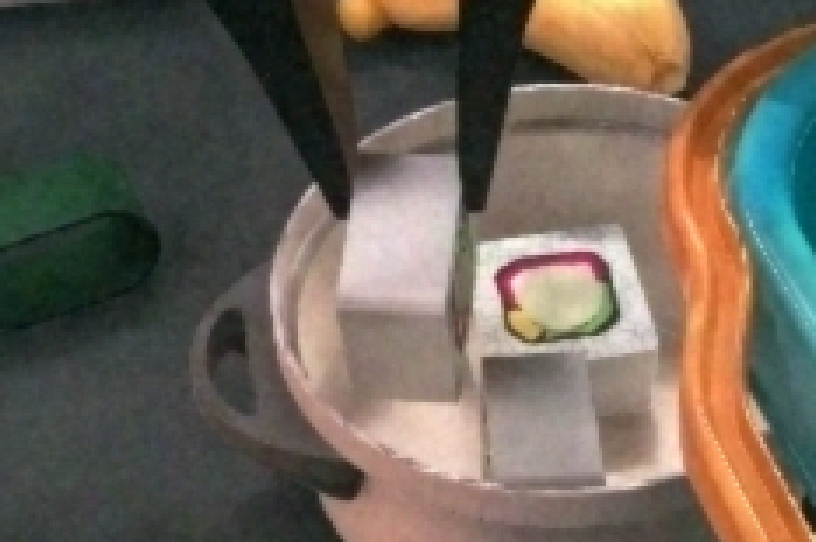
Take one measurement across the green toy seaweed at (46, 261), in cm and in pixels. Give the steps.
Actual size ~ 3.4 cm
Endpoints: (17, 173), (64, 314)
Size in pixels = sqrt((64 - 17)**2 + (314 - 173)**2) = 149 px
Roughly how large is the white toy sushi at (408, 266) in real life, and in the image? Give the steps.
Actual size ~ 5.0 cm
Endpoints: (396, 401), (418, 154)
Size in pixels = sqrt((418 - 396)**2 + (401 - 154)**2) = 248 px
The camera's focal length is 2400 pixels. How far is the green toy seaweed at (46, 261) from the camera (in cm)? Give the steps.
Distance = focal length * actual size / size in pixels = 2400 * 3.4 / 149 = 54.8 cm
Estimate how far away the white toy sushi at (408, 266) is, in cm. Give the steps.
Distance = focal length * actual size / size in pixels = 2400 * 5.0 / 248 = 48.4 cm
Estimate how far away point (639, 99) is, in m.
0.507
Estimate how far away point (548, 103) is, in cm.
51.3
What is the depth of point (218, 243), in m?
0.574
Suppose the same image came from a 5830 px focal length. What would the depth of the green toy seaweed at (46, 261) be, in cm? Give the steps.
Distance = focal length * actual size / size in pixels = 5830 * 3.4 / 149 = 133.0 cm
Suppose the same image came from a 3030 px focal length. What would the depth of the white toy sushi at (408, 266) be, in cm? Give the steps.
Distance = focal length * actual size / size in pixels = 3030 * 5.0 / 248 = 61.1 cm
